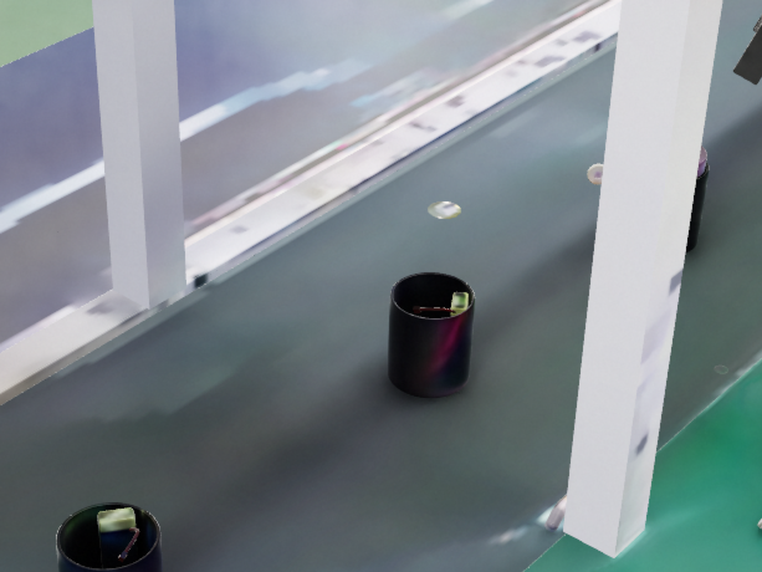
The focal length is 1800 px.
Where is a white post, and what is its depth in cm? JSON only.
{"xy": [661, 62], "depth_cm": 96.3}
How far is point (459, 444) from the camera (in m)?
1.276
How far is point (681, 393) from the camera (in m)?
1.340
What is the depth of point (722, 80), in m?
1.758
